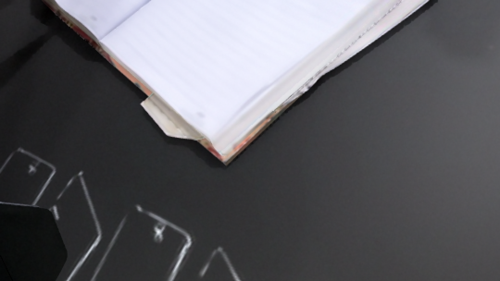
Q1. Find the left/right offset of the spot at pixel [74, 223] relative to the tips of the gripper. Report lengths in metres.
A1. The lateral move that lines the hand up with the spot at pixel [74, 223] is 0.13 m to the left.

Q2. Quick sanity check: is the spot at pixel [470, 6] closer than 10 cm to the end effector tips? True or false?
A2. false

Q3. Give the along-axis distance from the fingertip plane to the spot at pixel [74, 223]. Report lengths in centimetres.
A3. Ignoring sideways offset, the spot at pixel [74, 223] is ahead of the fingertips along the gripper's pointing direction by 14 cm.

